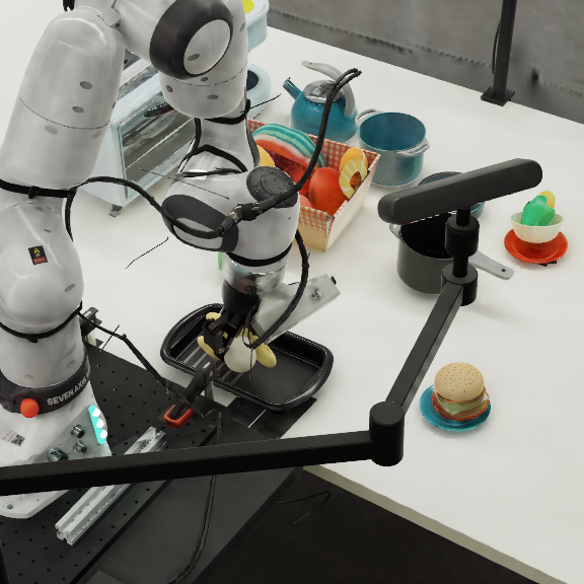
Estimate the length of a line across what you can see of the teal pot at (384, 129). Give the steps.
True span ≈ 13.5 cm
Edge pixels: (389, 111), (399, 186)
Span in pixels = √((399 − 389)² + (186 − 111)²) = 76 px
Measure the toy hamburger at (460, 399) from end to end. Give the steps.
True span ≈ 8.3 cm
Edge pixels: (453, 362), (464, 420)
Span in pixels = √((464 − 453)² + (420 − 362)²) = 59 px
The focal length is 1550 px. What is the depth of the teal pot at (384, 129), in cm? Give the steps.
Depth = focal length × true span ÷ span in pixels = 1550 × 13.5 ÷ 76 = 275.3 cm
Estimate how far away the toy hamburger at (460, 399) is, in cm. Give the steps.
Depth = focal length × true span ÷ span in pixels = 1550 × 8.3 ÷ 59 = 218.1 cm
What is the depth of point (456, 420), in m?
2.178
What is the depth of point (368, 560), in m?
2.984
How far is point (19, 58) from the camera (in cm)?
304.1
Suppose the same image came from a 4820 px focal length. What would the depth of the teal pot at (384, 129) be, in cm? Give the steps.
Depth = focal length × true span ÷ span in pixels = 4820 × 13.5 ÷ 76 = 856.2 cm
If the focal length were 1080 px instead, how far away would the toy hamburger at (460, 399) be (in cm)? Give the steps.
Depth = focal length × true span ÷ span in pixels = 1080 × 8.3 ÷ 59 = 151.9 cm
